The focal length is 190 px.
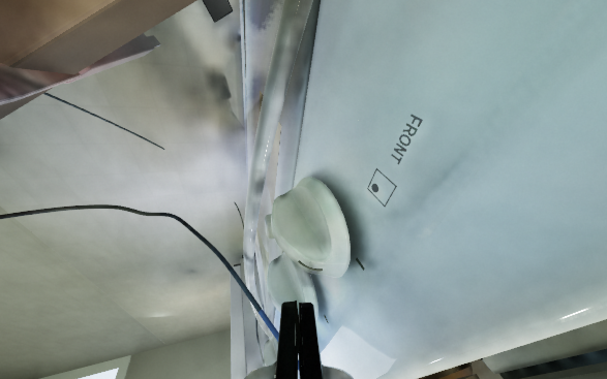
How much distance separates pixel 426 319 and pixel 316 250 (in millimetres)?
46

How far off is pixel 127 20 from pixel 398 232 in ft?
0.442

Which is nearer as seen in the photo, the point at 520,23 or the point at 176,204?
the point at 520,23

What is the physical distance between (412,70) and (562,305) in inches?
2.55

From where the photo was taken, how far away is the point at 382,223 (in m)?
0.076

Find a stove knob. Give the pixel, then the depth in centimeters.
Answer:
(311, 212), 9.9 centimeters

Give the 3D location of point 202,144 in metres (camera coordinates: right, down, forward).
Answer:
(-0.488, -0.213, 0.885)

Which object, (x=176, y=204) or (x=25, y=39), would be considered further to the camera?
(x=176, y=204)

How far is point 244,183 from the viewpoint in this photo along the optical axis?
1096 mm

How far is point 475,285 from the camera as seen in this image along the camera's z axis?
0.181ft

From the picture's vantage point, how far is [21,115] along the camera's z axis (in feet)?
2.066

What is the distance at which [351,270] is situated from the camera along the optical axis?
0.100m

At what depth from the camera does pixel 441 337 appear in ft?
0.222

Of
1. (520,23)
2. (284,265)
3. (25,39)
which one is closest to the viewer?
(520,23)

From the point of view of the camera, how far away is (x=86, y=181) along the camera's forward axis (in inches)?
32.61

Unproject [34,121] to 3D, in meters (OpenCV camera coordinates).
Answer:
(-0.988, -0.248, 0.651)

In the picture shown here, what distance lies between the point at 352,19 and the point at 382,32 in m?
0.018

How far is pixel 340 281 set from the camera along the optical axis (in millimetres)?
111
